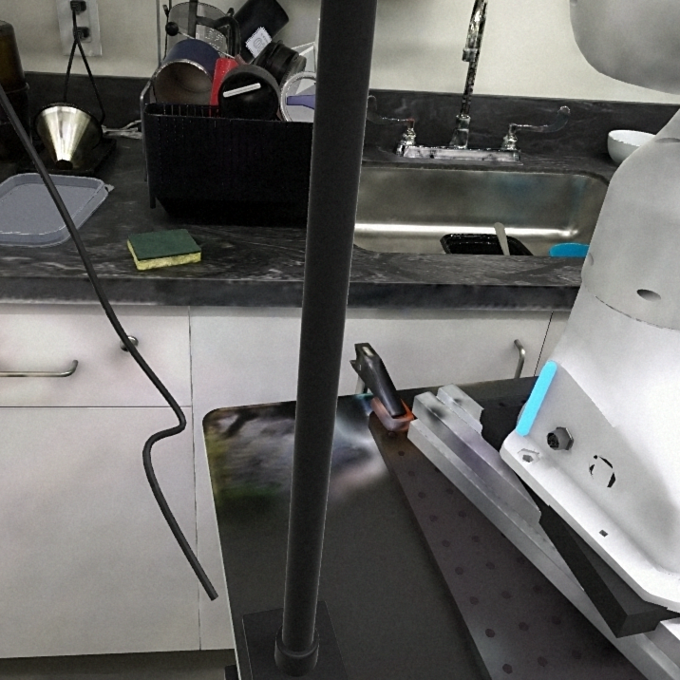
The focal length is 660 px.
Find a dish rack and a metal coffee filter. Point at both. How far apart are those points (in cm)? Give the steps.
Dish rack: at (263, 170), depth ≈ 88.0 cm
Metal coffee filter: at (57, 129), depth ≈ 106.2 cm
Offset across the image ≈ 35.9 cm
Depth offset = 106.2 − 88.0 = 18.2 cm
Straight-line distance = √(offset across the image² + depth offset²) = √(35.9² + 18.2²) = 40.2 cm
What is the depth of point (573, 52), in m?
1.31
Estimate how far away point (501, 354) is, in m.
0.92
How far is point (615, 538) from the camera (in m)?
0.44
